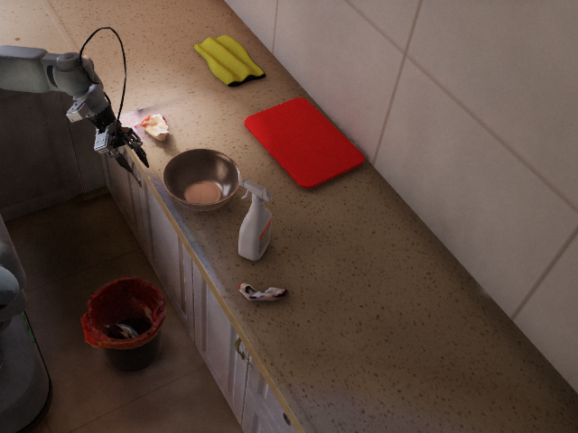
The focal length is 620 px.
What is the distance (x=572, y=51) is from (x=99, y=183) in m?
1.966

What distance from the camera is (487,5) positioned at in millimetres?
1290

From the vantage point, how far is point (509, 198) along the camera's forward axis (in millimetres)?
1431

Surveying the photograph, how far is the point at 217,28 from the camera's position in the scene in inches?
88.29

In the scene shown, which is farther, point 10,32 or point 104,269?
point 104,269

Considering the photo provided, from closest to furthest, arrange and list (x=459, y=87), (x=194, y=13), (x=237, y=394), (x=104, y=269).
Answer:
(x=459, y=87), (x=237, y=394), (x=194, y=13), (x=104, y=269)

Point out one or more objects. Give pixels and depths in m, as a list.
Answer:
- white spray bottle (255, 249): 1.557 m
- brown metal bowl (215, 173): 1.763 m
- yellow cloth (228, 69): 2.077 m
- red board (310, 155): 1.853 m
- red plastic bin bag (100, 312): 2.138 m

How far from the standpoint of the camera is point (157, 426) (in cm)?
210.6

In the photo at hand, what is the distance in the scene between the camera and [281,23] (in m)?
2.051

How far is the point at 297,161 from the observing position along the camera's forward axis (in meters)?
1.833

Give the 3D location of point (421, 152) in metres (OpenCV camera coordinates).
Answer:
(0.351, -0.171, 1.651)

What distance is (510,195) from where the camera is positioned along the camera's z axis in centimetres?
142.4

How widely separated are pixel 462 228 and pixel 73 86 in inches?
40.92

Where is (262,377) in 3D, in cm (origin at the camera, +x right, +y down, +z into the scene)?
(-7.0, 42.0, 162.0)

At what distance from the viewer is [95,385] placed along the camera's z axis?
217.5 centimetres

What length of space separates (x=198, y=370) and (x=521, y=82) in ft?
4.956

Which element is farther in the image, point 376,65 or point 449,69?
point 376,65

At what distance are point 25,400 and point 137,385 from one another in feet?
1.317
